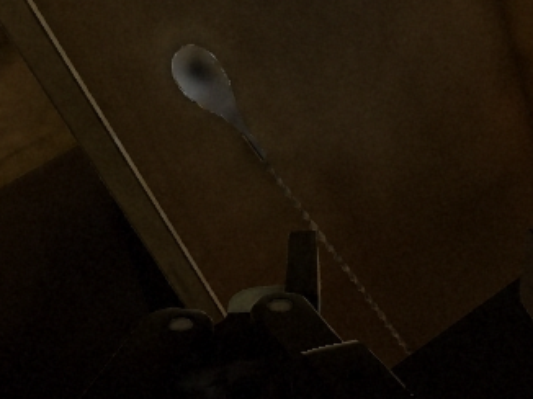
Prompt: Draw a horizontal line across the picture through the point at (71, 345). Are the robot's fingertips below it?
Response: No.

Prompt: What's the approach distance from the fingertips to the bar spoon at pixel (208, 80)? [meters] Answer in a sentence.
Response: To be level with the bar spoon at pixel (208, 80), the gripper must still advance 0.169 meters.

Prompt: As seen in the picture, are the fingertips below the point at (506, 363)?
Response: No.

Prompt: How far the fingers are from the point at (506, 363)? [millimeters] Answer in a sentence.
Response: From the fingertips, the distance to the point at (506, 363) comes to 119 millimeters.

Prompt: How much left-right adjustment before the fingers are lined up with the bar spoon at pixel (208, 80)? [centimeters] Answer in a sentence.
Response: For the fingers to line up with the bar spoon at pixel (208, 80), the hand should shift 7.9 centimeters left.

